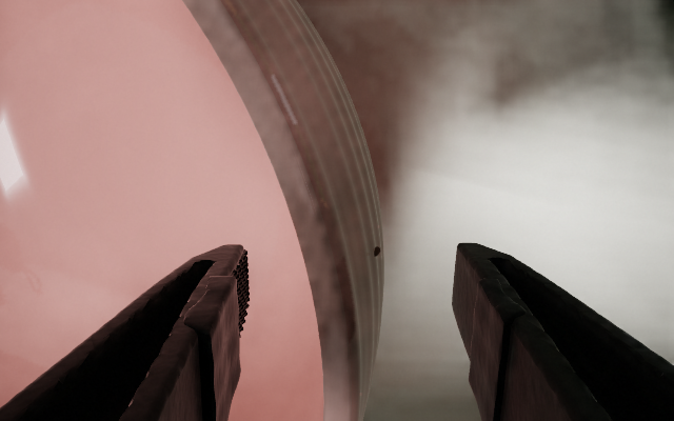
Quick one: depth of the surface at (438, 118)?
5 inches.
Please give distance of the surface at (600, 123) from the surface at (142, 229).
4 inches.
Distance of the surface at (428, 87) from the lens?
5 inches.
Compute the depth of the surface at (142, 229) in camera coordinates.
6 inches.
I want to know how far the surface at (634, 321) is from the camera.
5 inches.
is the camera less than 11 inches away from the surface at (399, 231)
Yes.
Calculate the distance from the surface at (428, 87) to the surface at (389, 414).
3 inches.
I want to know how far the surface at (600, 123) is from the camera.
5 inches.
